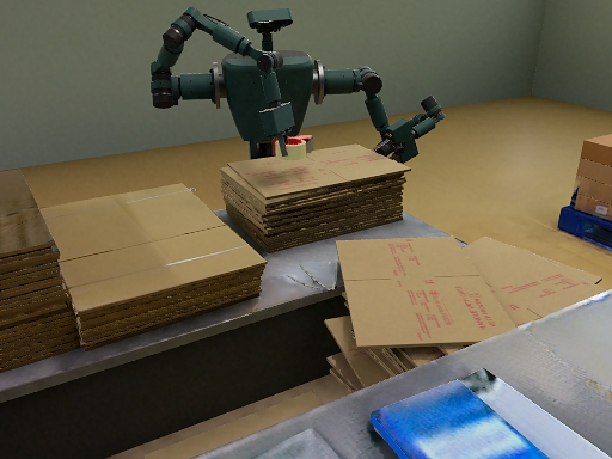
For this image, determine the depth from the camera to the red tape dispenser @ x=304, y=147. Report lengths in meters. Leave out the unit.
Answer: 1.75
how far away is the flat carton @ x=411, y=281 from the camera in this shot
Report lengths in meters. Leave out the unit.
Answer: 1.42
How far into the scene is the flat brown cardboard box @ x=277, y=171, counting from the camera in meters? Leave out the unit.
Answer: 1.87
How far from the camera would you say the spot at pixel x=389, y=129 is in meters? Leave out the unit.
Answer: 1.99
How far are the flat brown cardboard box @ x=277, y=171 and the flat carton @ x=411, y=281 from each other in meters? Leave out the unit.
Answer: 0.67
